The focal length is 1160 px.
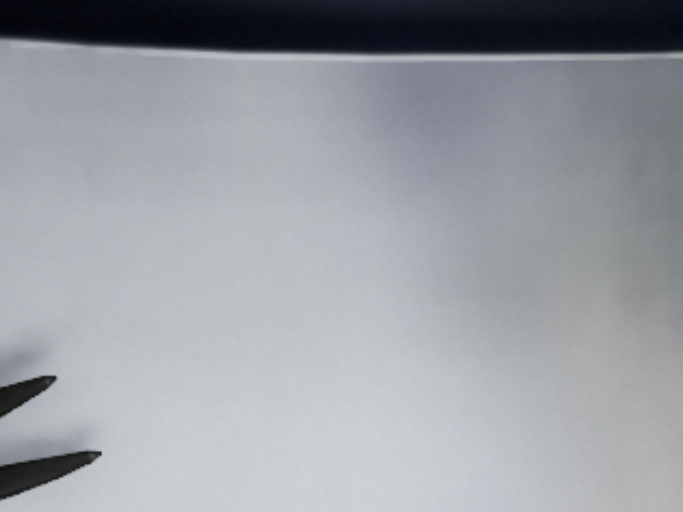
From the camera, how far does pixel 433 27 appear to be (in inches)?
3.21

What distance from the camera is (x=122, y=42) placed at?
79mm

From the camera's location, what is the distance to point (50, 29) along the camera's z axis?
7.7 centimetres

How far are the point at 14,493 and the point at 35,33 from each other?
133 mm

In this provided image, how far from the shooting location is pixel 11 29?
0.253 ft

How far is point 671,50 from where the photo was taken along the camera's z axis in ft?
0.287

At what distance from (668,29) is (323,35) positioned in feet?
0.086

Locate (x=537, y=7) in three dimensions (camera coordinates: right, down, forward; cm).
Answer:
(1.4, -1.8, 8.2)

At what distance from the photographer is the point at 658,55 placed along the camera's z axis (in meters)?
0.088

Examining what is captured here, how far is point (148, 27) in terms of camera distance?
0.256 feet

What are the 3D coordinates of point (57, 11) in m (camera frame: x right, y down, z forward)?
(-0.019, -0.016, 0.077)

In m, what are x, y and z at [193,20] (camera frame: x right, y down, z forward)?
(-0.010, -0.016, 0.078)

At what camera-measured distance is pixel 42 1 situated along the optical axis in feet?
0.250

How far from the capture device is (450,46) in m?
0.083
